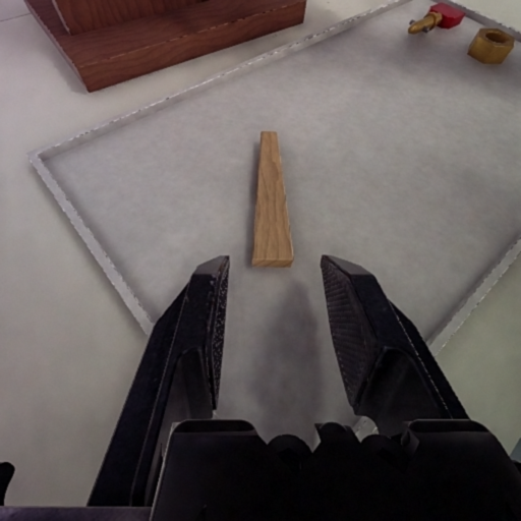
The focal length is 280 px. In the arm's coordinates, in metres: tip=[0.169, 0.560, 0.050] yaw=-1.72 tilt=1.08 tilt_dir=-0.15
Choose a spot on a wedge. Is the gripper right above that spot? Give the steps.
Wedge: pixel (274, 236)
Where the gripper would land: (271, 277)
Error right in the picture ≈ 0.001 m
Error up in the picture ≈ 0.016 m
Picture right, in the arm's axes = (cos(yaw), sin(yaw)) = (cos(-1.72), sin(-1.72)) = (-0.149, -0.989)
Picture up, in the arm's axes = (-sin(yaw), cos(yaw)) = (0.989, -0.149)
Move = error right · picture right + error up · picture up = 0.001 · (-0.149, -0.989) + 0.016 · (0.989, -0.149) = (0.016, -0.003) m
Target = tip + move = (0.169, 0.560) + (0.016, -0.003) = (0.185, 0.557) m
Length of the move = √(0.016² + (-0.003)²) = 0.016 m
Lined up (within 0.02 m)? 0.016 < 0.02, so yes
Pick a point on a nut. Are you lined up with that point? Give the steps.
Nut: pixel (484, 50)
Where the gripper would land: (271, 277)
Error right in the picture ≈ 0.161 m
Error up in the picture ≈ 0.186 m
Picture right, in the arm's axes = (cos(yaw), sin(yaw)) = (cos(-1.72), sin(-1.72)) = (-0.149, -0.989)
Picture up, in the arm's axes = (-sin(yaw), cos(yaw)) = (0.989, -0.149)
Move = error right · picture right + error up · picture up = 0.161 · (-0.149, -0.989) + 0.186 · (0.989, -0.149) = (0.160, -0.187) m
Target = tip + move = (0.169, 0.560) + (0.160, -0.187) = (0.329, 0.373) m
Length of the move = √(0.160² + (-0.187)²) = 0.246 m
Lined up (within 0.02 m)? 0.246 ≥ 0.02, so no
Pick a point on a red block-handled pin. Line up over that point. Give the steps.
Red block-handled pin: pixel (453, 18)
Where the gripper would land: (271, 277)
Error right in the picture ≈ 0.150 m
Error up in the picture ≈ 0.230 m
Picture right, in the arm's axes = (cos(yaw), sin(yaw)) = (cos(-1.72), sin(-1.72)) = (-0.149, -0.989)
Picture up, in the arm's axes = (-sin(yaw), cos(yaw)) = (0.989, -0.149)
Move = error right · picture right + error up · picture up = 0.150 · (-0.149, -0.989) + 0.230 · (0.989, -0.149) = (0.205, -0.183) m
Target = tip + move = (0.169, 0.560) + (0.205, -0.183) = (0.374, 0.377) m
Length of the move = √(0.205² + (-0.183)²) = 0.275 m
Already lined up (within 0.02 m)? 0.275 ≥ 0.02, so no
